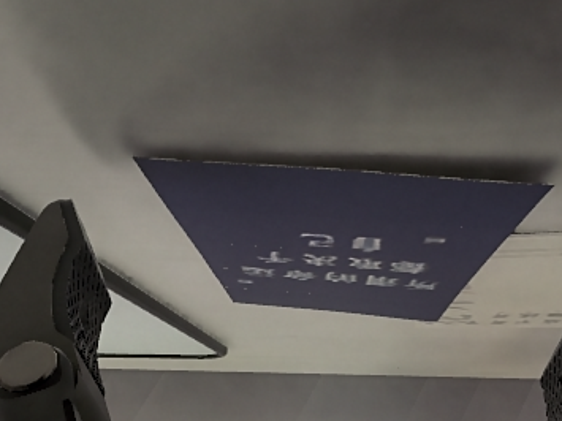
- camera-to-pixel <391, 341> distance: 33.9 centimeters
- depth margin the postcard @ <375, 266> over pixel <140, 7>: 9.8 centimeters
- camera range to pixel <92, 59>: 10.2 centimeters
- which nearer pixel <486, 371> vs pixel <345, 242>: pixel <345, 242>
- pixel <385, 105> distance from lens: 10.7 centimeters
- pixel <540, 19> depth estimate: 8.3 centimeters
